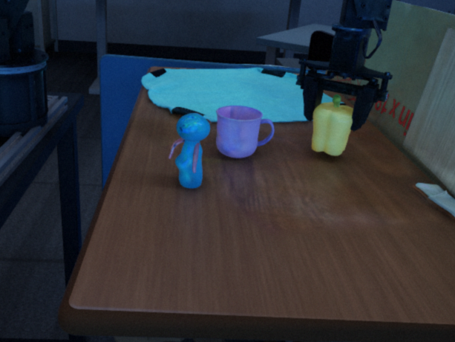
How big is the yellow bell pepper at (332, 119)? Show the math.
Real size ~ 6.7 cm
Edge pixels: (330, 155), (334, 95)
Size in the image = sqrt((334 - 330)**2 + (155 - 95)**2) = 60 px
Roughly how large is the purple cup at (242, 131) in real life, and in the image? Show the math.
Real size ~ 6.4 cm
Edge pixels: (216, 131), (273, 131)
Size in the image = 273 - 216 = 57 px
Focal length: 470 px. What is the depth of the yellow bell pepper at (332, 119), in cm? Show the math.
Distance = focal length * real size / size in the image = 470 * 6.7 / 60 = 52.5 cm
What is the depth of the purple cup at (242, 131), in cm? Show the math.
Distance = focal length * real size / size in the image = 470 * 6.4 / 57 = 52.8 cm
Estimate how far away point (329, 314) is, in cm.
30.4
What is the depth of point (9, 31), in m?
0.542
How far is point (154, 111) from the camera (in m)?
0.654
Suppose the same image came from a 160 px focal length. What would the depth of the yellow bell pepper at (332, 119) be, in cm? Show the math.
Distance = focal length * real size / size in the image = 160 * 6.7 / 60 = 17.9 cm
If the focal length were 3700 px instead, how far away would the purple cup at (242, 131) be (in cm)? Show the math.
Distance = focal length * real size / size in the image = 3700 * 6.4 / 57 = 415.4 cm
